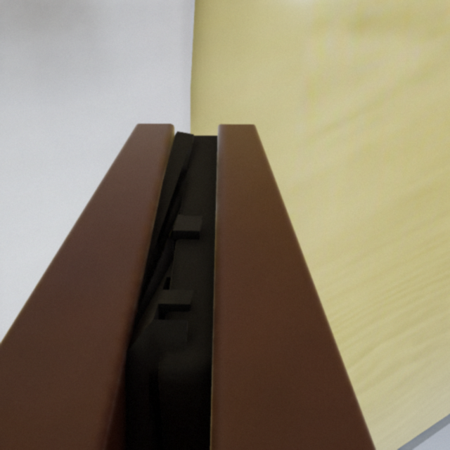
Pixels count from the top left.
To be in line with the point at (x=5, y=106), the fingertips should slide 4 centimetres to the left.
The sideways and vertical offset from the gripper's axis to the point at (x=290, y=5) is 2 centimetres to the right and 1 centimetre up.
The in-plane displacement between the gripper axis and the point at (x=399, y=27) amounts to 6 centimetres to the right and 0 centimetres up.
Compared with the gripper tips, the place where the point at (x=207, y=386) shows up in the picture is lower.
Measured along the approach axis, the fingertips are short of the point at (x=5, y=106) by 5 centimetres.
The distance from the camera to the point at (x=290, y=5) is 14 centimetres.
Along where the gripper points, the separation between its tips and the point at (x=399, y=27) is 11 centimetres.
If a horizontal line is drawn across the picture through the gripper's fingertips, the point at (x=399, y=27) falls above it.
